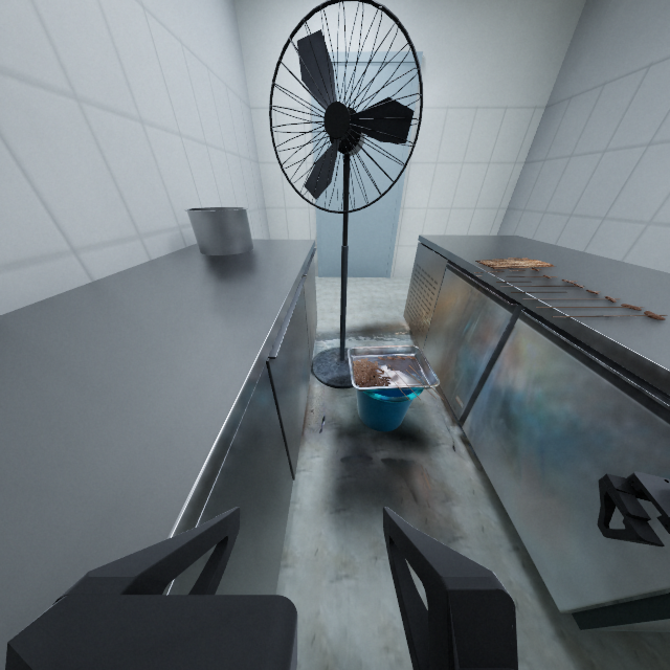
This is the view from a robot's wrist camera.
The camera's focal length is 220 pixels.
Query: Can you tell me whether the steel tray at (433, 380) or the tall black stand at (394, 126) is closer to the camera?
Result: The tall black stand.
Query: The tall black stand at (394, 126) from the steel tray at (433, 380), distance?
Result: 39.1 in.
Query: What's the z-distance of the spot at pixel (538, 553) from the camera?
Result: 26.1 in.
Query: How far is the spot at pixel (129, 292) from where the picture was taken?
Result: 27.8 in.
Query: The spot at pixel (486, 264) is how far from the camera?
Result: 38.1 in.
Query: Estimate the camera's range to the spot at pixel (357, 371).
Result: 42.1 in.
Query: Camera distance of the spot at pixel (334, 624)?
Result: 25.7 in.
